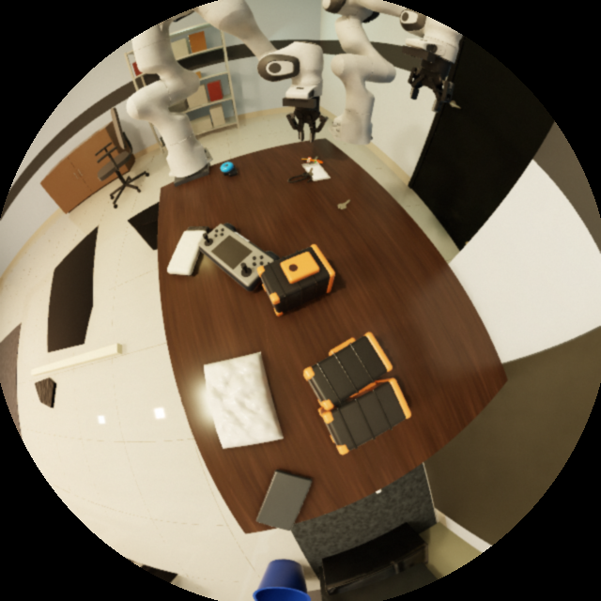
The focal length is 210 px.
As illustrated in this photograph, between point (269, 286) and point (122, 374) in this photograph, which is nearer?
point (269, 286)

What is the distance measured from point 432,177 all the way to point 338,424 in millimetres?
1993

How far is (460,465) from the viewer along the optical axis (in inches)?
21.00

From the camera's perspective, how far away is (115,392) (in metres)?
0.99

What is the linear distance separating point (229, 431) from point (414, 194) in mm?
2215

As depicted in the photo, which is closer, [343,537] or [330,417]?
[330,417]

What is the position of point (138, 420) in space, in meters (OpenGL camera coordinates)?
(-1.027, -0.759, -0.936)

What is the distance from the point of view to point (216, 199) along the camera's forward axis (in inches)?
23.24

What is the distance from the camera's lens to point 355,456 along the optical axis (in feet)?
1.06

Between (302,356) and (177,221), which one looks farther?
(177,221)

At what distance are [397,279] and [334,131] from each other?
73.9 centimetres

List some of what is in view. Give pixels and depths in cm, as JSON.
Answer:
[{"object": "white puffy square", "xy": [249, 397], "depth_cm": 34.1}]

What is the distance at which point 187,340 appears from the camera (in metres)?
0.42

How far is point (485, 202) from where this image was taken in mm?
990

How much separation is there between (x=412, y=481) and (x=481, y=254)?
122.8 cm

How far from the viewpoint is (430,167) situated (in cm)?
135.9

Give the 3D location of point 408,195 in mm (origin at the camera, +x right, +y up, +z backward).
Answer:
(1018, 983, -1672)

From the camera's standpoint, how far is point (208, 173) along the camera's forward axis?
2.167 feet
